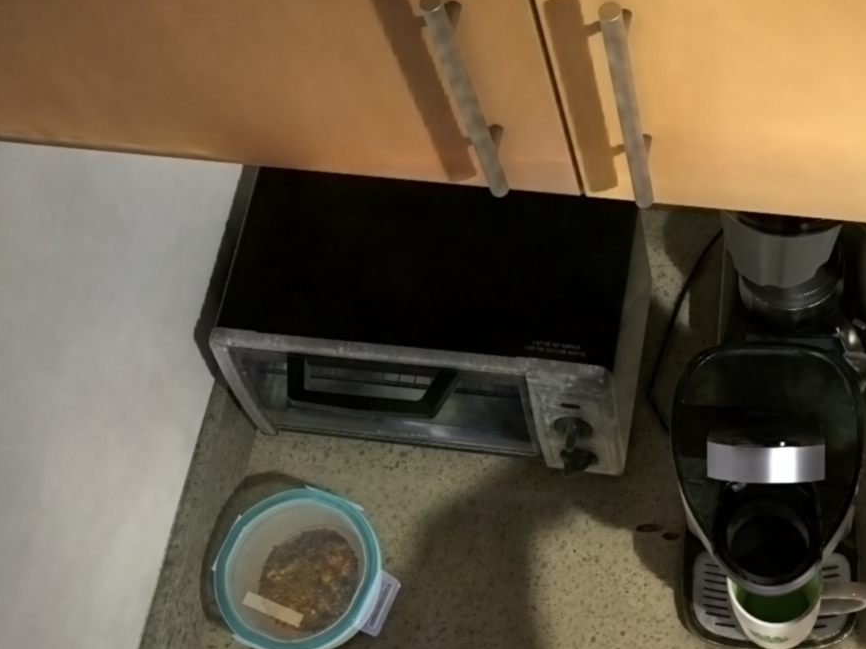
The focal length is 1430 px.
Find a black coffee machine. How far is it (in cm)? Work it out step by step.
Pixel: (746, 504)
Opposite edges: (682, 497), (857, 497)
Size in pixels = 857 − 682 = 175 px
Actual size ≈ 13.9 cm
Depth = focal length × actual size / size in pixels = 1430 × 13.9 / 175 = 113.6 cm
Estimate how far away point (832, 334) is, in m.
1.433
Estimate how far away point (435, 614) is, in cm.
145.4
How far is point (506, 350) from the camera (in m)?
1.329
